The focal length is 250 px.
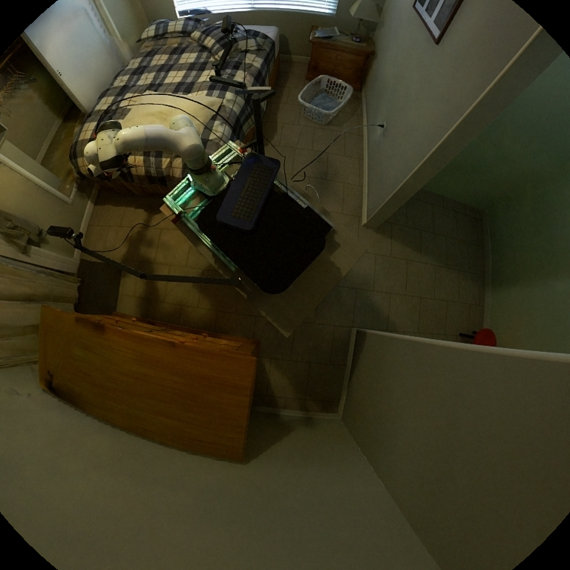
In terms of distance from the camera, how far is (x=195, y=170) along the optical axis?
3.505 feet

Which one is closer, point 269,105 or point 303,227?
point 303,227

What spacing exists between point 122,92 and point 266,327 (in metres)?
2.393

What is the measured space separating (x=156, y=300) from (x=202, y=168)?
4.128ft

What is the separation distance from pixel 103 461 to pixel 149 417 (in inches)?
13.14

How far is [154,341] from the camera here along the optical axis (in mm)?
1017

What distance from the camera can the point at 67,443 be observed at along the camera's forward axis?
2.184 feet

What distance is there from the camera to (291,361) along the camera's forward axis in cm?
187.1

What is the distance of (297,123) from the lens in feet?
6.966

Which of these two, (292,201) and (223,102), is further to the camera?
(223,102)

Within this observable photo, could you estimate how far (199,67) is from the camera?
4.691 feet

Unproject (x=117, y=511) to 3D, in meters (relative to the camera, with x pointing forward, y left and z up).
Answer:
(0.450, 0.555, -0.752)

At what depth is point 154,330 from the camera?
4.904ft

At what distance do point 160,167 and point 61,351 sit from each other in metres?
1.319

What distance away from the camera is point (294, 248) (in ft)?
3.370

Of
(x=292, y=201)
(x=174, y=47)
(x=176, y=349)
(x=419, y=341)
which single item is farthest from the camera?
(x=174, y=47)

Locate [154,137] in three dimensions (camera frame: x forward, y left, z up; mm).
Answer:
(750, 498, 560)
